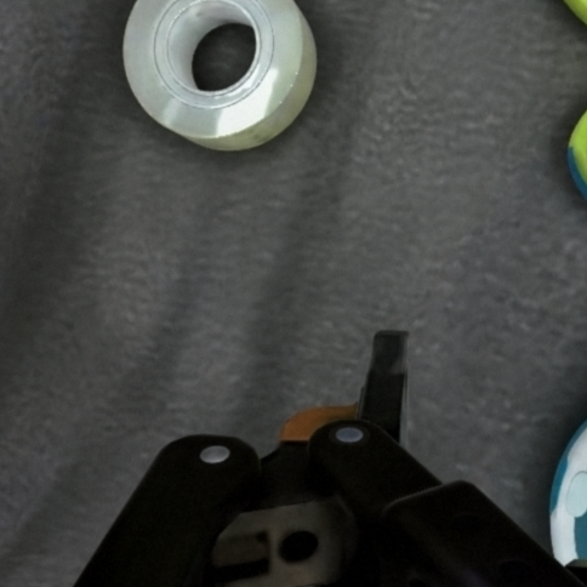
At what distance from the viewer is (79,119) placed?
0.857ft

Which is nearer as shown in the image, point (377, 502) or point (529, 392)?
point (377, 502)

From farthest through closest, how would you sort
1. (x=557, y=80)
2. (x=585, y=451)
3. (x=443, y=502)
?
(x=557, y=80)
(x=585, y=451)
(x=443, y=502)

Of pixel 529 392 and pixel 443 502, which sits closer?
pixel 443 502

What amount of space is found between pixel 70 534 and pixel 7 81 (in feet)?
0.466

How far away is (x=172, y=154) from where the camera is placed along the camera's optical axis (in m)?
0.259

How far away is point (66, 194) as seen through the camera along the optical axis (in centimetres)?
26.3

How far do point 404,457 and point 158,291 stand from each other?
0.517 ft

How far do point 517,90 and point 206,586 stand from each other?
0.565 ft

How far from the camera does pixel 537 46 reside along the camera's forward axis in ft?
0.760

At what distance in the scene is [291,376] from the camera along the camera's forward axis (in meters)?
0.250

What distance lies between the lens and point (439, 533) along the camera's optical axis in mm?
90

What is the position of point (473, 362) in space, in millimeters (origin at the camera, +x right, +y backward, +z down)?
(53, -237, 20)

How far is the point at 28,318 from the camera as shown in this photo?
0.263m

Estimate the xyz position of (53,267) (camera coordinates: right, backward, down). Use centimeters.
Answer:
(-7.3, -26.4, -0.8)

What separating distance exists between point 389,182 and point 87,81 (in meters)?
0.098

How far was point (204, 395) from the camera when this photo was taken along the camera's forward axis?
253 mm

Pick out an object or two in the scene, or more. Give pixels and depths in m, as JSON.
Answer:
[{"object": "tape roll", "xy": [226, 112], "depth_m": 0.234}]
